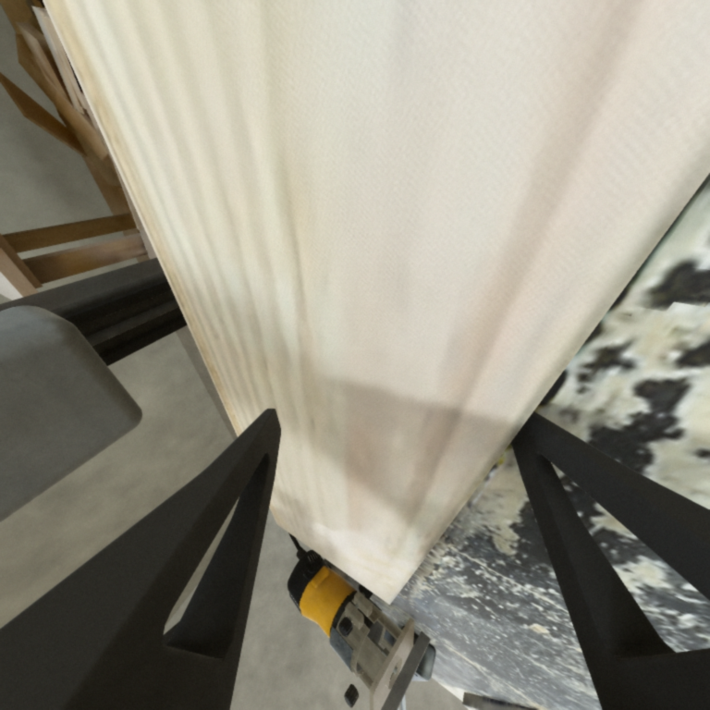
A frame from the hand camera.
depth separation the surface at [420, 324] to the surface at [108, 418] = 229 millimetres.
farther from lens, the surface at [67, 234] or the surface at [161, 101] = The surface at [67, 234].
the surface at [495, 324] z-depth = 73 millimetres.
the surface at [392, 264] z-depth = 78 millimetres.
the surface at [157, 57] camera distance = 78 millimetres.
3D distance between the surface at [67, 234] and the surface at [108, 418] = 1568 millimetres.
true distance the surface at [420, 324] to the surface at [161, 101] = 112 millimetres.
